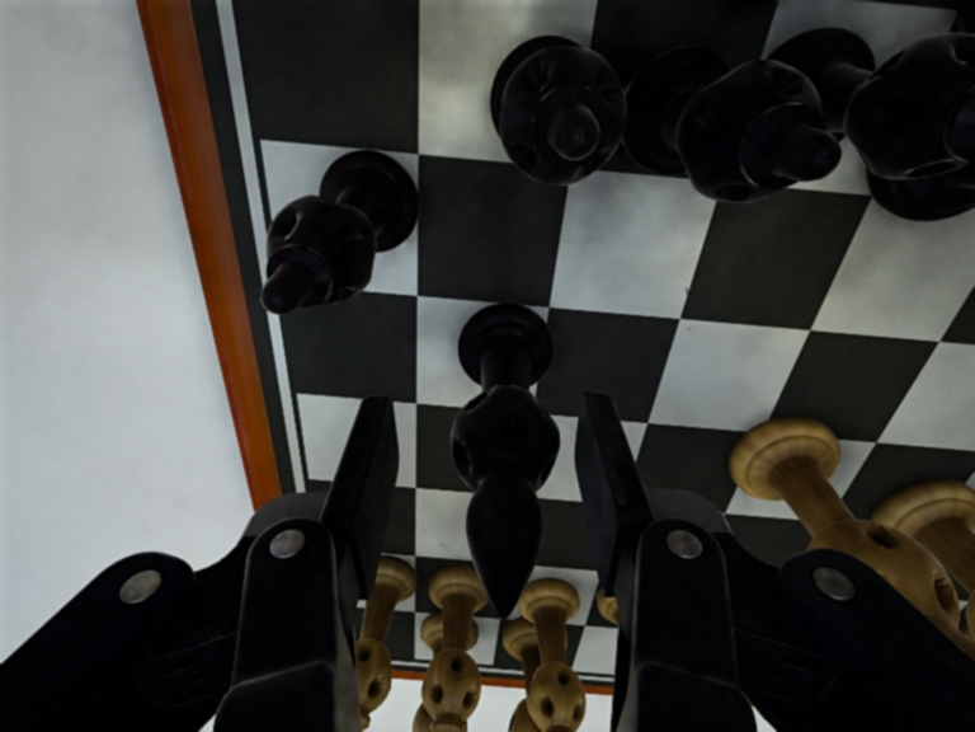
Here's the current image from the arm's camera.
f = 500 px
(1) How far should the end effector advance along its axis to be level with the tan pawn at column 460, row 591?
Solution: 3.2 centimeters
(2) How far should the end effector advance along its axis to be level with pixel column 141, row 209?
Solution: 6.1 centimeters
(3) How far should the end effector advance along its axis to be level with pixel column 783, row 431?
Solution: 3.3 centimeters
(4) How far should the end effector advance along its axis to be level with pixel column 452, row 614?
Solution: 2.3 centimeters
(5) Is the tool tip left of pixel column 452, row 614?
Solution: No
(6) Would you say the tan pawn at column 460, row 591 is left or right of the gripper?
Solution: Left
